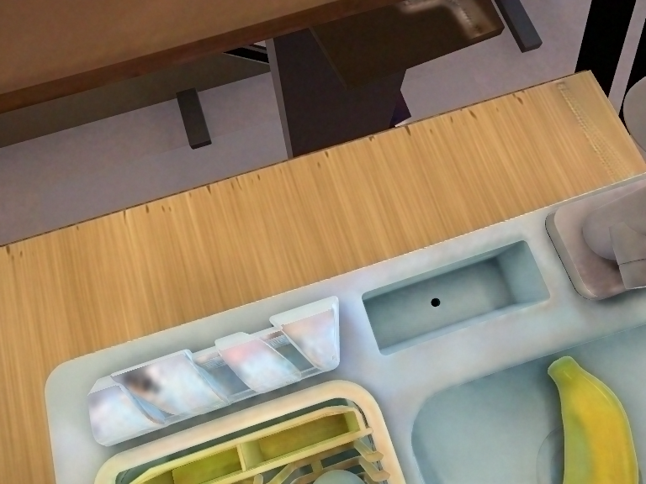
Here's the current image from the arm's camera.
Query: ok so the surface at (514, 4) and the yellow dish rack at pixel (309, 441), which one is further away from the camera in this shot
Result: The surface at (514, 4).
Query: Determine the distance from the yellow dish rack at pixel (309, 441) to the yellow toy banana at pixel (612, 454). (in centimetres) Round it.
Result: 16 centimetres.
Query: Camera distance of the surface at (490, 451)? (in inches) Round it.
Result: 9 inches.
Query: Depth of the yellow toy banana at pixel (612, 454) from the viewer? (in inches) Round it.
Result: 8 inches.
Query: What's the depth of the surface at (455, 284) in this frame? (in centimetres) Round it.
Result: 24 centimetres.
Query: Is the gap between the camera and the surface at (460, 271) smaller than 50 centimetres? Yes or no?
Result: Yes.
